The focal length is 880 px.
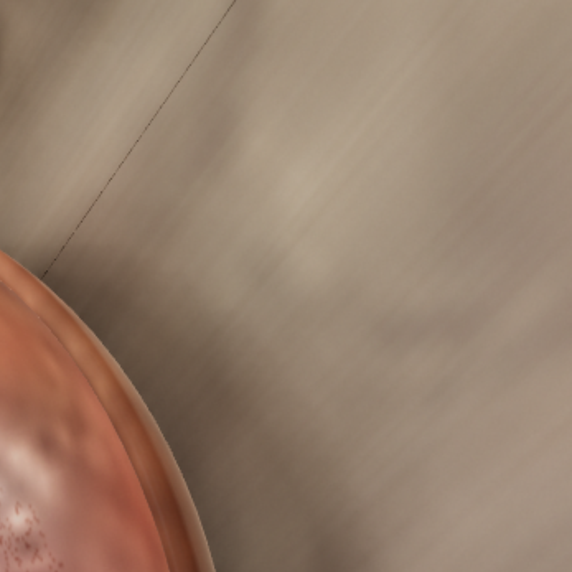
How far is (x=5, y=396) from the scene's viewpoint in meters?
0.212

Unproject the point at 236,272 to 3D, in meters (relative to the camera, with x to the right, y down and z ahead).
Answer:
(-0.011, -0.003, 0.199)

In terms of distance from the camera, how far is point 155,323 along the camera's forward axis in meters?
0.208

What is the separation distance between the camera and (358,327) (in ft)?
0.605

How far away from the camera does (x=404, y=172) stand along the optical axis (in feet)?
0.606

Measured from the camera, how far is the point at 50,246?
0.742 feet

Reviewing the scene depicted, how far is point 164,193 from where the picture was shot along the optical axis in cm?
21.1

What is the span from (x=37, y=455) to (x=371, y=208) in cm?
9.8

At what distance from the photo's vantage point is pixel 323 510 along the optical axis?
182mm

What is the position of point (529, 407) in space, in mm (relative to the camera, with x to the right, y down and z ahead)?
(44, 23, 167)

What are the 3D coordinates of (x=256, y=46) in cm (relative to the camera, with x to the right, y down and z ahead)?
(-0.7, -5.2, 20.4)

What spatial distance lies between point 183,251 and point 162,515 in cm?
8.0

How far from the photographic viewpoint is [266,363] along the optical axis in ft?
0.633

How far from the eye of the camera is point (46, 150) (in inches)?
9.06

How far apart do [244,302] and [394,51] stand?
5.8cm

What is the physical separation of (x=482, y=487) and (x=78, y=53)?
0.475 feet

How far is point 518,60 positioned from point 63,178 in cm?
11.1
